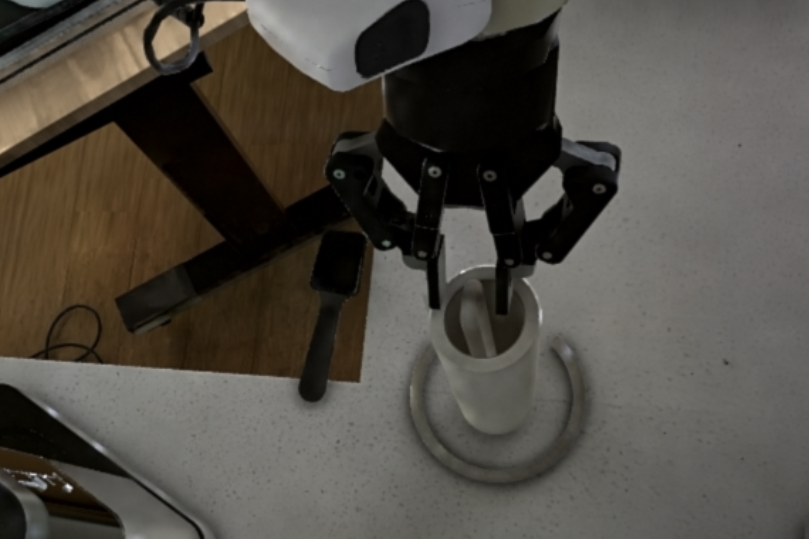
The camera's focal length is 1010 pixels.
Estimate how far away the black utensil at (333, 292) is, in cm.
87.0
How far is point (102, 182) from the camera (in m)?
2.037
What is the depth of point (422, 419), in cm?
83.1
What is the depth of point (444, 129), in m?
0.416
